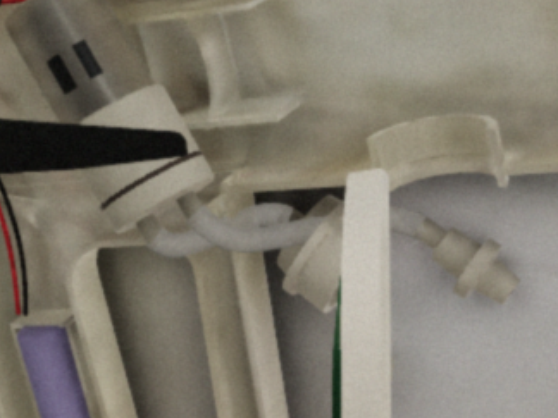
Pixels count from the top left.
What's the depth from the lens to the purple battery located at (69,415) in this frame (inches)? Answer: 16.2
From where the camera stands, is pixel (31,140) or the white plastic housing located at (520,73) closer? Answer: pixel (31,140)
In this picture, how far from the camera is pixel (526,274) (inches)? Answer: 13.9
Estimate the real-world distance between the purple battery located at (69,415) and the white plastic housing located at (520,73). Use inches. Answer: 6.4
